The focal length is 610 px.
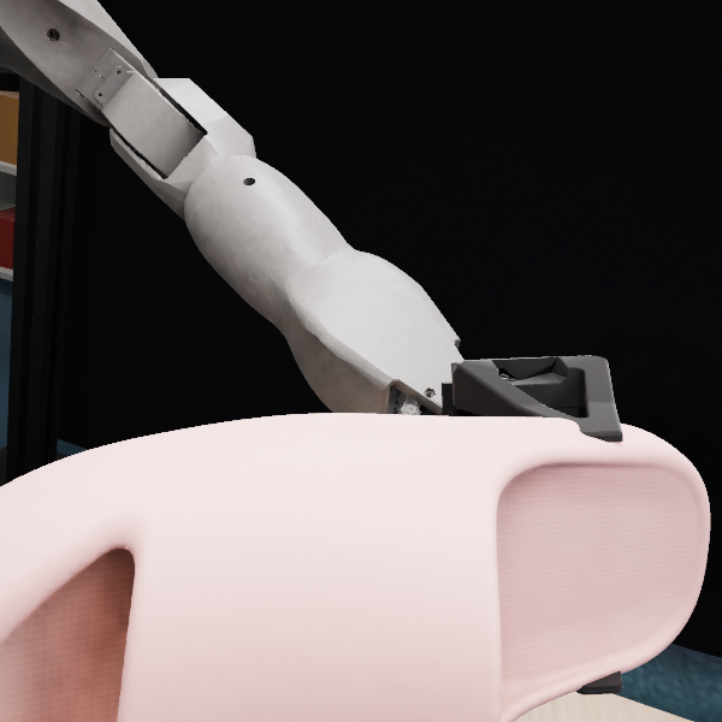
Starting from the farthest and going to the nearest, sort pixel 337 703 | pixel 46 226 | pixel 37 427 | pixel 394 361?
pixel 37 427
pixel 46 226
pixel 394 361
pixel 337 703

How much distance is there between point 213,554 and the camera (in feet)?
0.423

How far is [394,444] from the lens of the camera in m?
0.160

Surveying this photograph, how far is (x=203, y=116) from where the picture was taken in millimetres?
559

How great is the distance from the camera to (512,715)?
0.189m

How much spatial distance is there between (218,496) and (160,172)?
52.2cm

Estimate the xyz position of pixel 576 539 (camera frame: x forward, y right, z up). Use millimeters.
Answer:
(205, 71, -58)

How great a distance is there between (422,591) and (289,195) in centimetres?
42.3

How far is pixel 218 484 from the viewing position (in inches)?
5.47

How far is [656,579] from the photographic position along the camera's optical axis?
0.224 m

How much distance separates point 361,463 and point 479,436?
0.046 m

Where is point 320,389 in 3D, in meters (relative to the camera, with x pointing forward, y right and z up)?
(0.475, -0.032, -0.021)

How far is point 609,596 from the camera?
21.6 centimetres

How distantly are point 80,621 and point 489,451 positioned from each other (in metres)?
0.113

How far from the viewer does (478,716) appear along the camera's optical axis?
122 millimetres

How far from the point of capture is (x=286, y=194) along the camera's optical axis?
19.74 inches

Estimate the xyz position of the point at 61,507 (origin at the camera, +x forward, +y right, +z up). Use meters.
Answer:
(0.130, -0.065, -0.031)

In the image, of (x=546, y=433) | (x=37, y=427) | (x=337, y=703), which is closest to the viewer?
(x=337, y=703)

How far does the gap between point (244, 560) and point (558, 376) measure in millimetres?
180

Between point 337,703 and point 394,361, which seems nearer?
point 337,703

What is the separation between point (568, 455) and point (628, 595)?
2.66 inches

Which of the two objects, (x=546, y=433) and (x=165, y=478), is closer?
(x=165, y=478)
